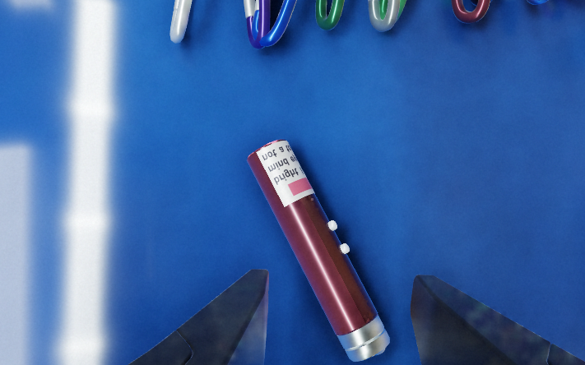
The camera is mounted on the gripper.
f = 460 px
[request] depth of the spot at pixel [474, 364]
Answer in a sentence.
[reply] The spot at pixel [474, 364] is at a depth of 76 mm.
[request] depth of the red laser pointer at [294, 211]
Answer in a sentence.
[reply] The red laser pointer at [294, 211] is at a depth of 123 mm.
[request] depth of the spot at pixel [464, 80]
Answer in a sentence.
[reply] The spot at pixel [464, 80] is at a depth of 148 mm.
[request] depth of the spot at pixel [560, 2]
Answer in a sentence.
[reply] The spot at pixel [560, 2] is at a depth of 155 mm.
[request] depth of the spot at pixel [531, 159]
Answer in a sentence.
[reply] The spot at pixel [531, 159] is at a depth of 144 mm.
